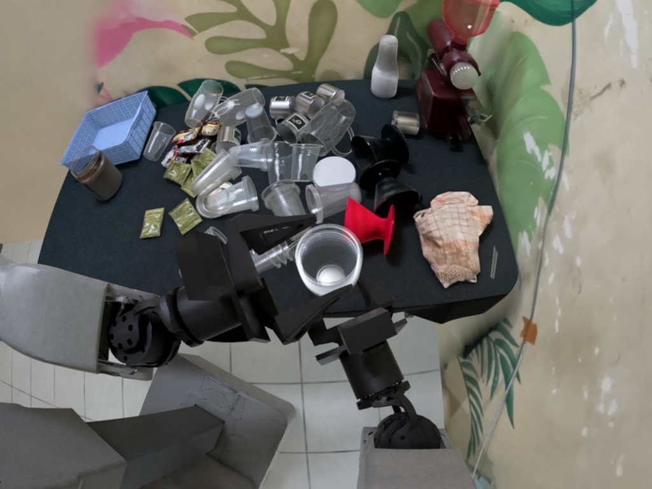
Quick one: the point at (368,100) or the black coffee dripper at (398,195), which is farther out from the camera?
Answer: The point at (368,100).
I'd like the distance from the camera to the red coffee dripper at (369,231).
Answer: About 18 inches.
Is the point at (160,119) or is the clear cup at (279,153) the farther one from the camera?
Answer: The point at (160,119).
